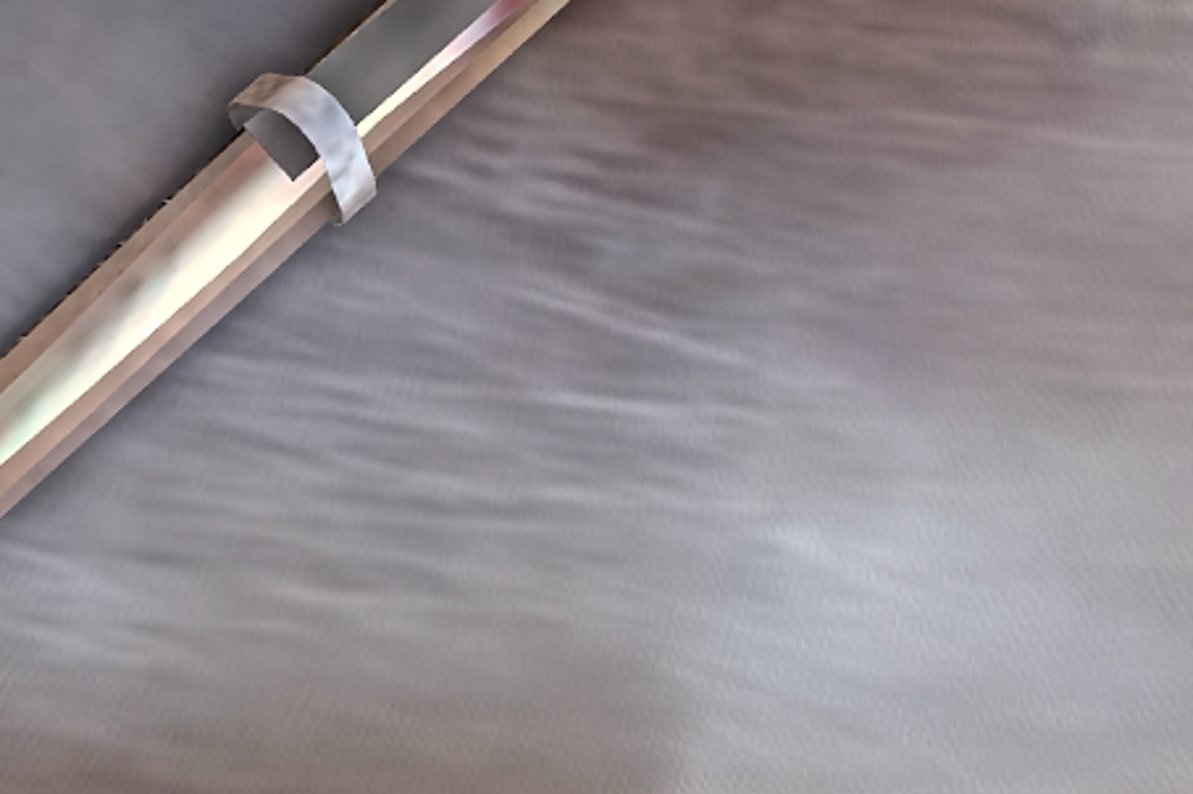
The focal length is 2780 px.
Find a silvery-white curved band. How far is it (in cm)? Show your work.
Pixel: (303, 109)
Opposite edges: (253, 81), (370, 198)
Apparent size = sqrt((370 - 253)^2 + (198 - 81)^2) = 165 px
Physical size: about 4.4 cm
Depth = focal length * physical size / apparent size = 2780 * 4.4 / 165 = 74.1 cm
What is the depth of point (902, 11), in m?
0.814
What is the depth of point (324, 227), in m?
0.754
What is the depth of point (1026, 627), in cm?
76.3
